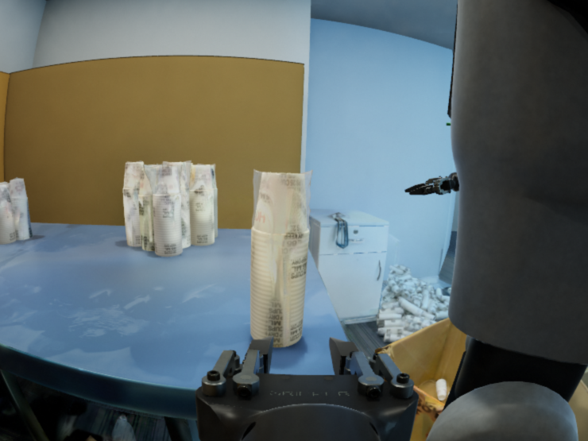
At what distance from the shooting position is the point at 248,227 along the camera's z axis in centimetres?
174.0

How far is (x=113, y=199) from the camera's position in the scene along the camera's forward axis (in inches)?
58.43

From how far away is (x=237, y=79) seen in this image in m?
1.55

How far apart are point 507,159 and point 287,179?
0.581ft

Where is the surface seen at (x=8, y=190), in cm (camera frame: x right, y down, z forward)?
(-70.3, -7.6, 50.4)

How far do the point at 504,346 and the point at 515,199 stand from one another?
115 millimetres

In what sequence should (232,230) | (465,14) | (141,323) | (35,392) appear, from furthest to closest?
(35,392)
(232,230)
(141,323)
(465,14)

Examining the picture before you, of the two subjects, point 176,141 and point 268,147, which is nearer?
point 176,141

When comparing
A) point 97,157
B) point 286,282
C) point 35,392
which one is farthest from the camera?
point 97,157

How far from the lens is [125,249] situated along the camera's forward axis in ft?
1.86

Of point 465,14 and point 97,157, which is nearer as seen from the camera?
point 465,14

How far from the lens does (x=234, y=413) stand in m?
0.09

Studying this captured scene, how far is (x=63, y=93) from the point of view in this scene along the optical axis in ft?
4.15

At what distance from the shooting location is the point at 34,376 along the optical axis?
0.665ft

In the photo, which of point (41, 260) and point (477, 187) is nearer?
point (477, 187)

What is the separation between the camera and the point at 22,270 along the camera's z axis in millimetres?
383

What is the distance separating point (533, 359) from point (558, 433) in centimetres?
7.8

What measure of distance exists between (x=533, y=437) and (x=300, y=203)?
0.903 feet

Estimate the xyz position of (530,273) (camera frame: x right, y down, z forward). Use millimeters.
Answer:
(167, 37, 166)

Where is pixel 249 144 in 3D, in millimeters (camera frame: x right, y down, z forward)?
(-252, -429, 1648)

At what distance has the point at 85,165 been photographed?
1396 millimetres

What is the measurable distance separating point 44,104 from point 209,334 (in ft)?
6.00

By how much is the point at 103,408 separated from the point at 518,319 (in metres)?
1.53
